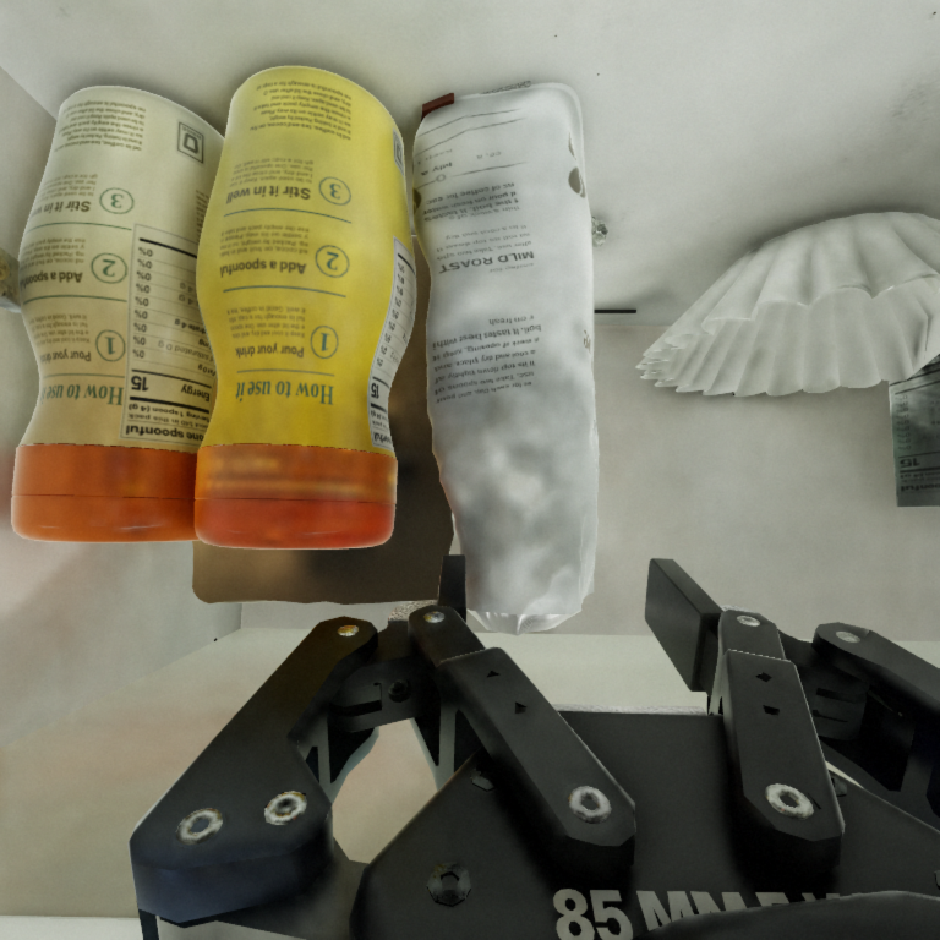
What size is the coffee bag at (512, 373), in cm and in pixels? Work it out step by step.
Actual size: about 19.8 cm
Edges: (493, 90), (531, 631)
Apparent size = sqrt((531 - 493)^2 + (631 - 90)^2) = 542 px
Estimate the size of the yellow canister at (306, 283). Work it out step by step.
Actual size: about 13.5 cm
Edges: (298, 445), (317, 68)
Apparent size = sqrt((317 - 298)^2 + (445 - 68)^2) = 377 px
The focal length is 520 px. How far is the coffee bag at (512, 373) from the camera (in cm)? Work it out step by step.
Distance from the camera = focal length * actual size / apparent size = 520 * 19.8 / 542 = 19.0 cm
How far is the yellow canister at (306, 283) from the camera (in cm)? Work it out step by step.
Distance from the camera = focal length * actual size / apparent size = 520 * 13.5 / 377 = 18.6 cm
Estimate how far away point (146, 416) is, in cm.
19.1
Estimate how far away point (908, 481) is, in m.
0.365
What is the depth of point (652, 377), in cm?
37.4
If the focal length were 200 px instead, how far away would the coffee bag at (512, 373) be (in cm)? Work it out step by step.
Distance from the camera = focal length * actual size / apparent size = 200 * 19.8 / 542 = 7.3 cm
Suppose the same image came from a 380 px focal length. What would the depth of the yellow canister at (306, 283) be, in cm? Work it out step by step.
Distance from the camera = focal length * actual size / apparent size = 380 * 13.5 / 377 = 13.6 cm
